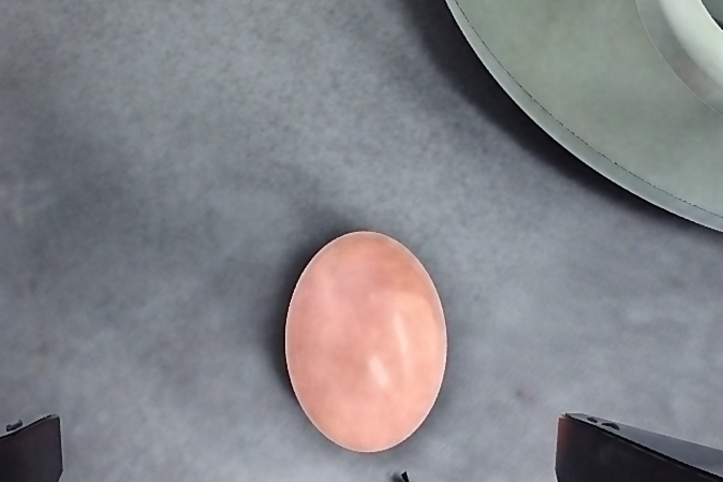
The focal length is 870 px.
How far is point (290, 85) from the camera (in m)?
0.272
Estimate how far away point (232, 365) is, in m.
0.248
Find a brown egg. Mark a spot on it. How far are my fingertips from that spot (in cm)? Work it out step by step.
Where the fingertips would meet: at (309, 454), depth ≈ 13.0 cm
Brown egg: at (343, 349), depth ≈ 20.7 cm
Ahead = object depth - fingertip depth = 20.7 - 13.0 = 7.7 cm
Right of the fingertips ≈ 0.8 cm
Down from the fingertips ≈ -1.2 cm
Straight-line distance = √(ahead² + right² + down²) = √(7.7² + 0.8² + (-1.2)²) = 7.8 cm
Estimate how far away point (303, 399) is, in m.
0.218
